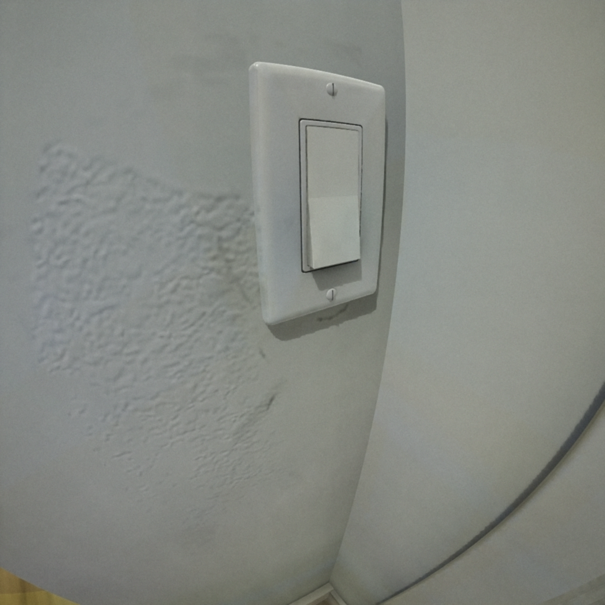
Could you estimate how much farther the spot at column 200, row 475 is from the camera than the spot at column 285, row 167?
approximately 4.9 centimetres
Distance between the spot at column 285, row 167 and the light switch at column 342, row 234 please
approximately 4.1 centimetres
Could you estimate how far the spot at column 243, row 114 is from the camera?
approximately 9.8 centimetres
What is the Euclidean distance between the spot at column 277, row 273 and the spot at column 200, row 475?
approximately 13.3 centimetres
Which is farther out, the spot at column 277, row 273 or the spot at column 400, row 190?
the spot at column 400, row 190
